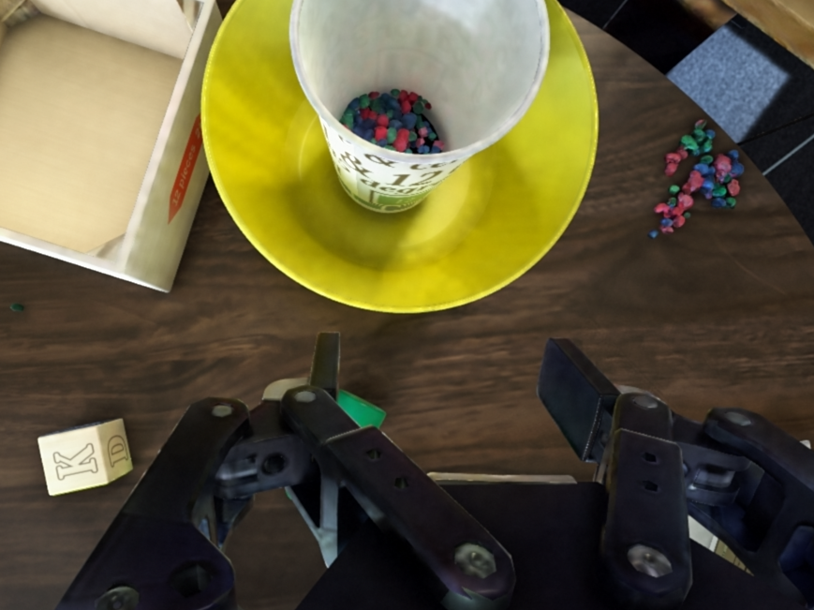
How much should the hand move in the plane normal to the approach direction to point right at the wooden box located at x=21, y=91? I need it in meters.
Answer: Move 0.209 meters left and 0.085 meters up.
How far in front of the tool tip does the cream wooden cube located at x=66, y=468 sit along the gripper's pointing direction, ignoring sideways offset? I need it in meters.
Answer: Close to 0.044 meters.
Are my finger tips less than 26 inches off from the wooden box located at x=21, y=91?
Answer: Yes
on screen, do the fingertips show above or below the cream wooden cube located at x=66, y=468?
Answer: In the image, the fingertips are above the cream wooden cube located at x=66, y=468.
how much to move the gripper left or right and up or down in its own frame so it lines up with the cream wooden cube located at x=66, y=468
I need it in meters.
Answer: Move the gripper 0.169 meters left and 0.083 meters down.
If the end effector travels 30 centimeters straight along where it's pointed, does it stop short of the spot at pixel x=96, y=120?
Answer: No
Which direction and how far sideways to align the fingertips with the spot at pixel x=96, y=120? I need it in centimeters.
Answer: It's 16.8 centimeters left.
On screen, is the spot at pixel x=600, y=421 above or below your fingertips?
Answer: The spot at pixel x=600, y=421 appears below the fingertips in the picture.
